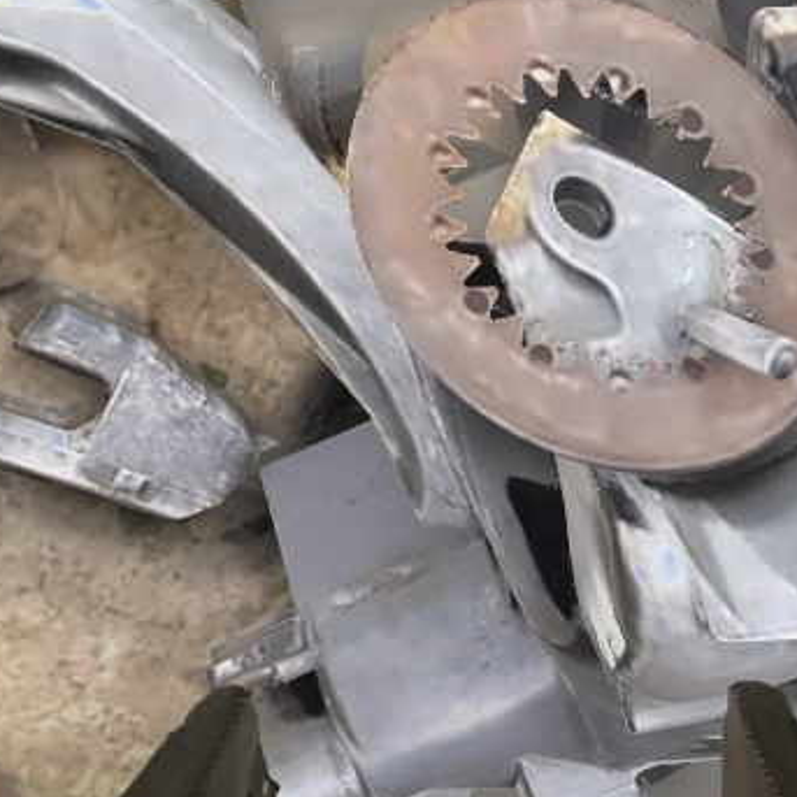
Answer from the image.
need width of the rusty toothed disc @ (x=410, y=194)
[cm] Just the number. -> 11.5
